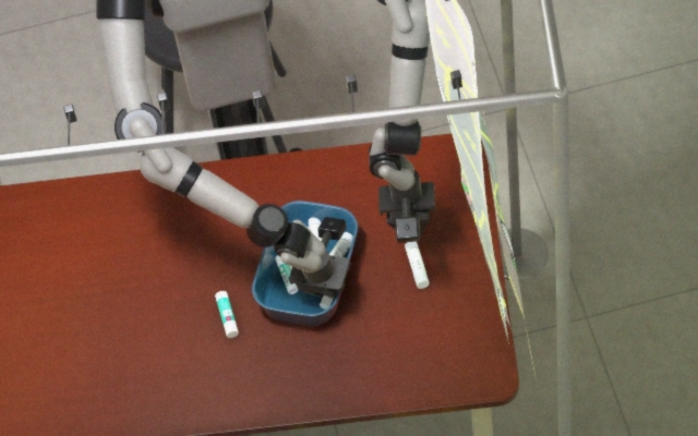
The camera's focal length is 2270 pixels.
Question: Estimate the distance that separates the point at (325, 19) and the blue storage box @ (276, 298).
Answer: 1.5 metres.

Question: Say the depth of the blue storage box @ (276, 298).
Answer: 4.2 metres.

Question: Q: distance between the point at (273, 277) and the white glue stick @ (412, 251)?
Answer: 0.3 metres.

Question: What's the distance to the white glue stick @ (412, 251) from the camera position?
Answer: 4.2 metres.

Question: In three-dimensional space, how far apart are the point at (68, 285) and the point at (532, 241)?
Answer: 1.3 metres.

